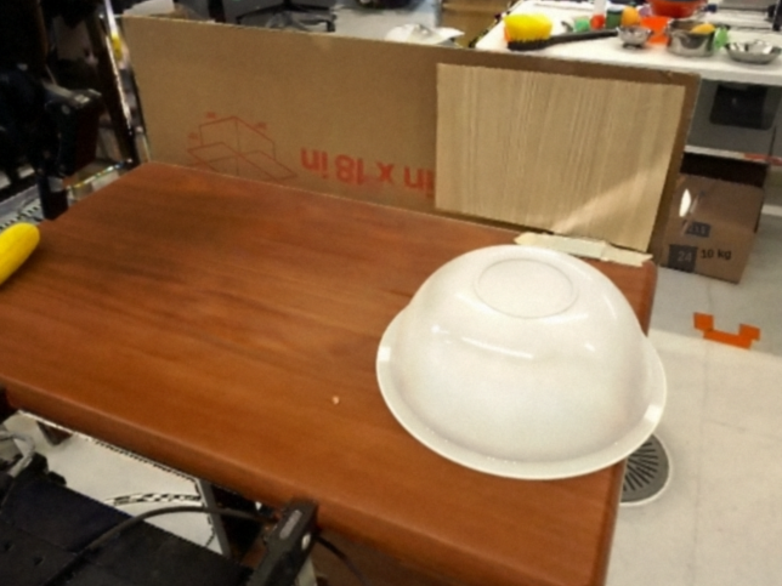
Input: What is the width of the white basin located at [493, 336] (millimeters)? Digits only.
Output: 174
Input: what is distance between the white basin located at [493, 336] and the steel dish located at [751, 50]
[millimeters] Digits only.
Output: 1479
